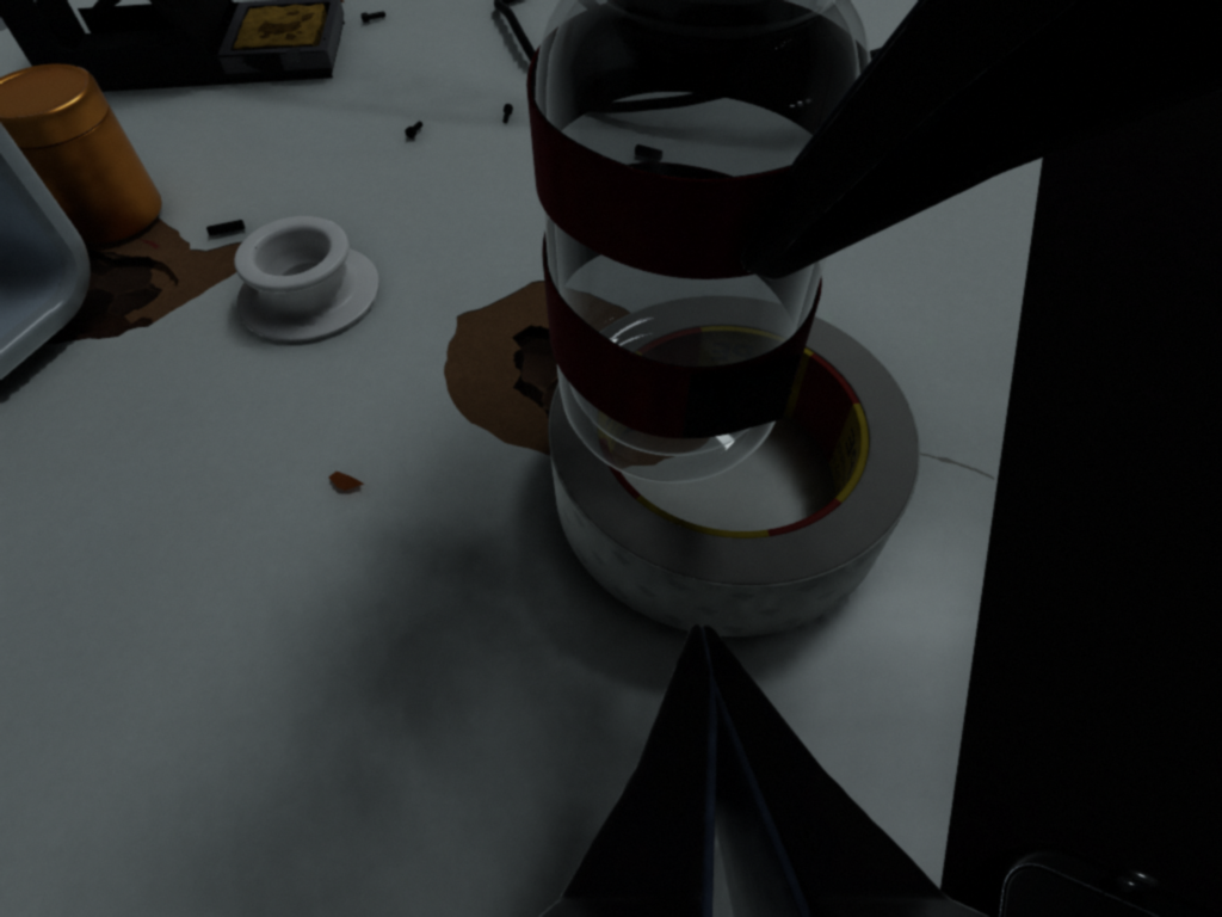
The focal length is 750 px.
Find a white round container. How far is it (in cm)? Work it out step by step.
Pixel: (292, 253)
Edge pixels: (243, 282), (378, 274)
Apparent size = sqrt((378 - 243)^2 + (282 - 274)^2) = 135 px
True size: about 5.4 cm
Distance = focal length * true size / apparent size = 750 * 5.4 / 135 = 30.0 cm
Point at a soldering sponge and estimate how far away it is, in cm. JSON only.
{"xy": [270, 36], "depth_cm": 42.3}
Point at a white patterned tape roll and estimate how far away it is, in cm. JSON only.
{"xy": [846, 398], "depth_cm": 24.1}
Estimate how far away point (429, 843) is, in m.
0.197
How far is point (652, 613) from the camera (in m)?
0.228
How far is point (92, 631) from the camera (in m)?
0.232
